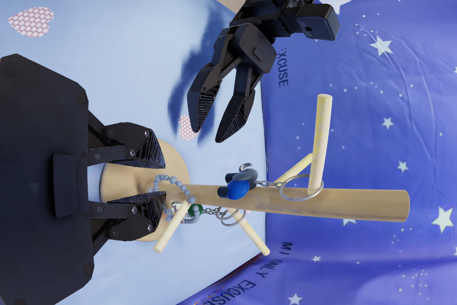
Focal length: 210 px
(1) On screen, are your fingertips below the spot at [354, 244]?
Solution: no
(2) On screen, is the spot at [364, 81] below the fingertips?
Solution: no
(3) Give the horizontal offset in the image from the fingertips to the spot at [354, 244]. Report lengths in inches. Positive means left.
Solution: -11.8
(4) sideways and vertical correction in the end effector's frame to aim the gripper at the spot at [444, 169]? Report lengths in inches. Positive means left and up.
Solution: [-17.0, 0.7]
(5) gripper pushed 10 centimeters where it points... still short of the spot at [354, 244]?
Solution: yes
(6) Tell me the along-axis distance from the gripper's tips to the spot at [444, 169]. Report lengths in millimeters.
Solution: 92
